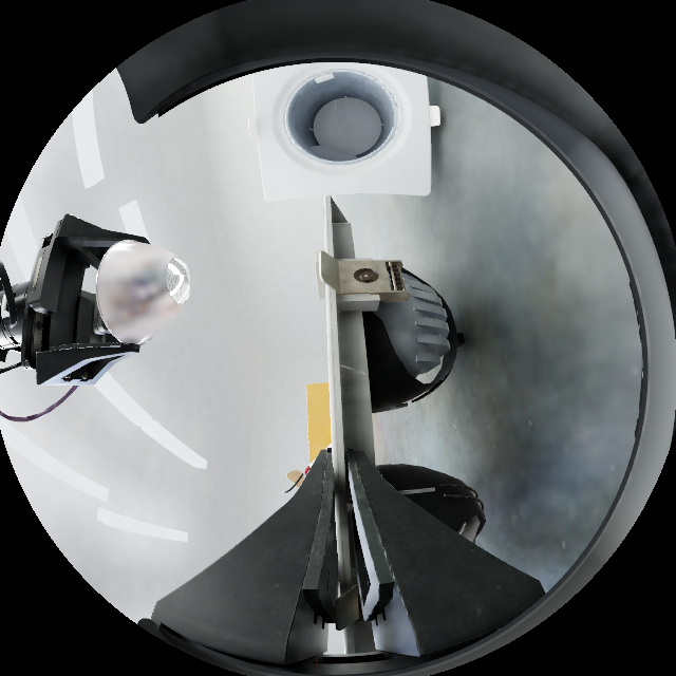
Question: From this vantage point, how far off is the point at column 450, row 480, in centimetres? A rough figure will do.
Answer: In camera coordinates, the point at column 450, row 480 has a depth of 11 cm.

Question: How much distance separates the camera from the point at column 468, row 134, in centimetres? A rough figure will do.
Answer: From the look of it, the point at column 468, row 134 is 10 cm from the camera.

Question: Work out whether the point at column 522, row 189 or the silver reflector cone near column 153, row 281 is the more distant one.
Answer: In terms of distance to the camera, between the point at column 522, row 189 and the silver reflector cone near column 153, row 281 the larger belongs to the silver reflector cone near column 153, row 281.

